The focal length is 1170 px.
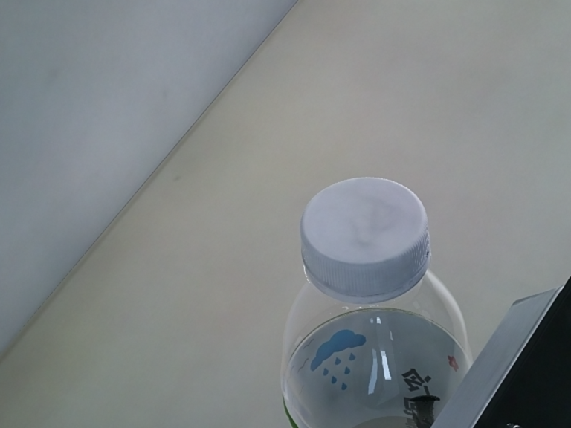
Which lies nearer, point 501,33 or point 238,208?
point 238,208

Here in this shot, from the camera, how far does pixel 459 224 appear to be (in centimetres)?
67.1

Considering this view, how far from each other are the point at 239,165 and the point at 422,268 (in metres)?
0.365

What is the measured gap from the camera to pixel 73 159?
641mm

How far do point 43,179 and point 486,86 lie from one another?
0.956 feet

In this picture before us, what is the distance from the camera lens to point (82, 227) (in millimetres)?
671

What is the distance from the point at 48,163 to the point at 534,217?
0.273m

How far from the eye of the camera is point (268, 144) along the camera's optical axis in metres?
0.729

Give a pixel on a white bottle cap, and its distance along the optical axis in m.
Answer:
(363, 241), 0.357 m

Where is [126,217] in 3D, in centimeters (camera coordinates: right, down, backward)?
(-9.4, 0.2, -69.8)

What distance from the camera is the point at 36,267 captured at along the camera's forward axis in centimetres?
64.2

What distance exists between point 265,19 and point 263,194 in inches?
5.82

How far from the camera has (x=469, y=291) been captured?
63.8 cm

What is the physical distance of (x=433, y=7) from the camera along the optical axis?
0.804 meters

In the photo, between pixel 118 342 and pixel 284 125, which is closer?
pixel 118 342

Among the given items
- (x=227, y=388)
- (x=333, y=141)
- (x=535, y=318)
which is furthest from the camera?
(x=333, y=141)

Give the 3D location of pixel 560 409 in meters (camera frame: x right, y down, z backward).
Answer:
(0.079, 0.056, -0.338)

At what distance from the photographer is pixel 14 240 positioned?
0.617 m
